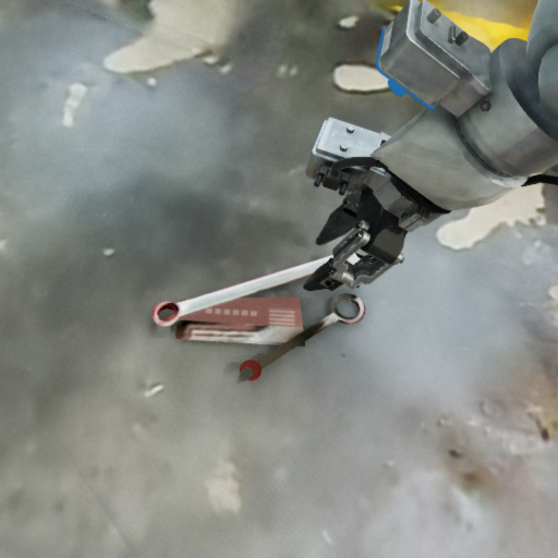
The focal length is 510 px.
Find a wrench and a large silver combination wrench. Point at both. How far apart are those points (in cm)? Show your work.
Wrench: at (277, 354), depth ≈ 43.4 cm
Large silver combination wrench: at (216, 296), depth ≈ 47.0 cm
Offset across the image ≈ 7.4 cm
Depth offset = 47.0 - 43.4 = 3.6 cm
Distance = sqrt(offset across the image^2 + depth offset^2) = sqrt(7.4^2 + 3.6^2) = 8.2 cm
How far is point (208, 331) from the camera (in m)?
0.454
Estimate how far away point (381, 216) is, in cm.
37.3
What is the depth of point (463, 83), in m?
0.275
